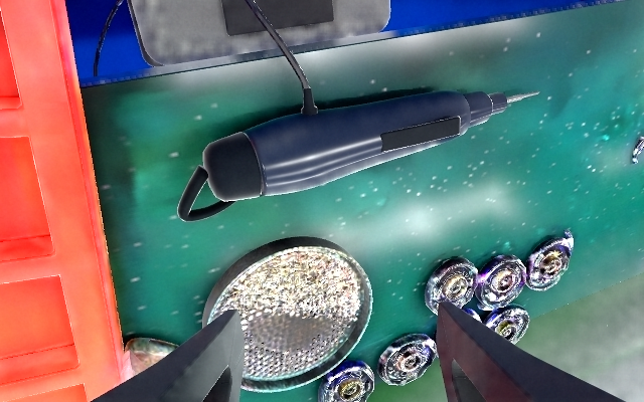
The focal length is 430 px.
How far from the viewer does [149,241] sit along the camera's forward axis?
0.250m

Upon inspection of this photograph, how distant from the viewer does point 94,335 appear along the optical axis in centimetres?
23.2

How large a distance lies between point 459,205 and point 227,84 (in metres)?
0.198

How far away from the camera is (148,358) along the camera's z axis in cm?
26.5

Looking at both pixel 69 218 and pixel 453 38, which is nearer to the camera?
pixel 69 218

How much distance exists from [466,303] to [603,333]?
0.774 ft

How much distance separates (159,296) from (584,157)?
35.3 cm

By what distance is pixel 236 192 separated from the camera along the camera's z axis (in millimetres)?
217

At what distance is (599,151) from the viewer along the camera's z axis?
36.9 centimetres

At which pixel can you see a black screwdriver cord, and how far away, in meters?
(262, 20), 0.219 meters

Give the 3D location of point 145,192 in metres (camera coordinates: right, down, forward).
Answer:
(-0.098, -0.005, 0.238)

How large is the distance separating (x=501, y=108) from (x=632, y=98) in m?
0.163

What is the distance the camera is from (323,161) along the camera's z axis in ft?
0.735

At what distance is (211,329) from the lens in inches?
3.78

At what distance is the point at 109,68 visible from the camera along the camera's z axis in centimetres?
86.2

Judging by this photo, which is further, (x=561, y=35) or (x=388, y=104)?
(x=561, y=35)

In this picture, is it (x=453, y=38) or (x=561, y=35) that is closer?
(x=453, y=38)

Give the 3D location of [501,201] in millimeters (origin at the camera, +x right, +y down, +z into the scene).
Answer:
(146, 0, 348)
